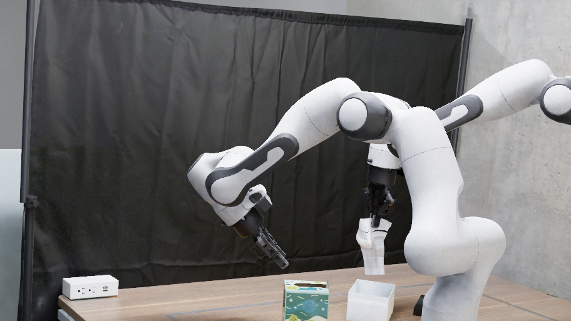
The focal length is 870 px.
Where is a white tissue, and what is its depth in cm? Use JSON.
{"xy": [372, 245], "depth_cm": 241.8}
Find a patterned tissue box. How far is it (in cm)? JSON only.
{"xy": [300, 301], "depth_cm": 217.4}
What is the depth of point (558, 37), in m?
2.795
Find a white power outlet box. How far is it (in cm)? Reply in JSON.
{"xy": [84, 291], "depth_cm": 241.5}
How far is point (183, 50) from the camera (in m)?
2.533
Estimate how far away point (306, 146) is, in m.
1.972
